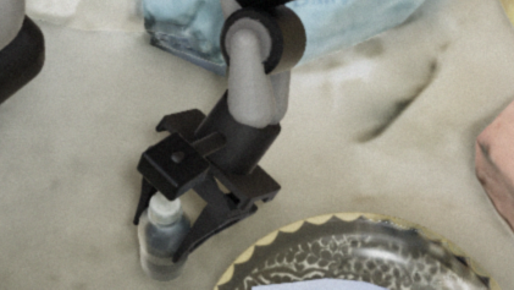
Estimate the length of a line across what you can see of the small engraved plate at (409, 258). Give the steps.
Real size ≈ 6.0 cm
Edges: (357, 211), (357, 281)
Apparent size = 281 − 211 = 70 px
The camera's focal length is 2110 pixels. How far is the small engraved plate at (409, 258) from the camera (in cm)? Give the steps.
Distance from the camera = focal length × real size / apparent size = 2110 × 6.0 / 70 = 180.9 cm
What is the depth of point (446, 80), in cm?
194.7
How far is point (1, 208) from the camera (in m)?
1.854
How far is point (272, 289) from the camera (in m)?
1.797
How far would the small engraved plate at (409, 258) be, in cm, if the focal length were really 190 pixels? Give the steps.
Distance from the camera = focal length × real size / apparent size = 190 × 6.0 / 70 = 16.3 cm
